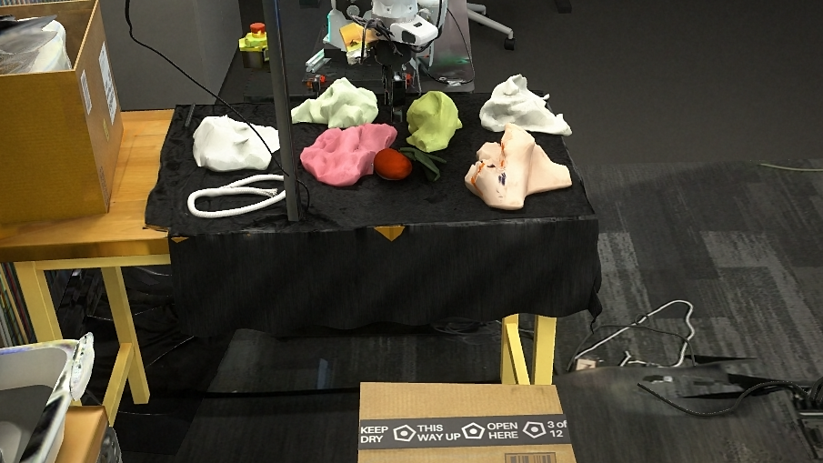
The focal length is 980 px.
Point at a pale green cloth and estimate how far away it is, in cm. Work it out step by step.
Pixel: (334, 104)
Edges: (300, 105), (377, 101)
Apparent span = sqrt((377 - 300)^2 + (105 - 101)^2) = 77 px
Real span ≈ 18.1 cm
Distance = focal length * real span / apparent span = 980 * 18.1 / 77 = 230.4 cm
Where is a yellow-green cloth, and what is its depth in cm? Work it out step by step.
Pixel: (438, 123)
Edges: (414, 145), (449, 98)
Apparent span = sqrt((449 - 414)^2 + (145 - 98)^2) = 59 px
Real span ≈ 12.9 cm
Distance = focal length * real span / apparent span = 980 * 12.9 / 59 = 214.3 cm
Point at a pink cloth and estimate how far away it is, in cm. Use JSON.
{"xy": [336, 158], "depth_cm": 205.3}
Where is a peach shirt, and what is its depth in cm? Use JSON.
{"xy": [501, 173], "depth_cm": 196.4}
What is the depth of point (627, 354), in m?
2.96
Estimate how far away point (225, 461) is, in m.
2.63
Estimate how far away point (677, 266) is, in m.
3.33
